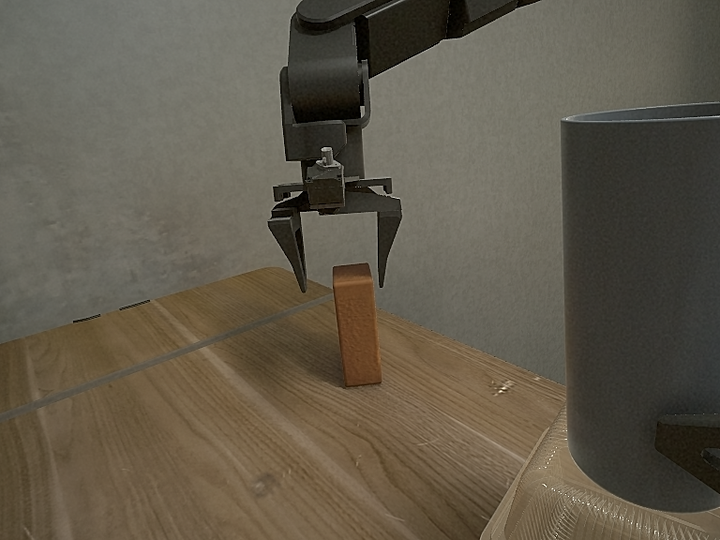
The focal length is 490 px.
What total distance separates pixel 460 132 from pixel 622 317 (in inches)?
40.17

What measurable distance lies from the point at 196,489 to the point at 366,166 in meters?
0.74

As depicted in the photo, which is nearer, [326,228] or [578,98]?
[326,228]

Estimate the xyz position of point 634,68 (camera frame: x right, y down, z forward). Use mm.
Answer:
(884, -648, 1564)

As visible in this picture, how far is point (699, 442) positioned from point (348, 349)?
1.041 ft

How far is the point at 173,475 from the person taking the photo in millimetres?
381

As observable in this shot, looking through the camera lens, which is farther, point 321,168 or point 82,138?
point 82,138

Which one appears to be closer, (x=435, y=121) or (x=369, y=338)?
(x=369, y=338)

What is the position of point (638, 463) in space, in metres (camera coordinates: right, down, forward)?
(0.114, 0.079, 0.199)

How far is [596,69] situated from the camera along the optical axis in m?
1.43

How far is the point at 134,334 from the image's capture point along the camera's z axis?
65.0cm

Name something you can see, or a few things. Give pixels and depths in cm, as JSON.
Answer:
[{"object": "orange brick block", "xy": [361, 332], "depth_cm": 45.6}]

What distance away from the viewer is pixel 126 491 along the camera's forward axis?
369mm

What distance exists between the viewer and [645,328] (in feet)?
0.58

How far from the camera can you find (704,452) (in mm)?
176

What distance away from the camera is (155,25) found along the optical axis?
0.71 m

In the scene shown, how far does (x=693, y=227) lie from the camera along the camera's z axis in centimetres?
15.8

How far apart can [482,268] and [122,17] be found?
0.95m
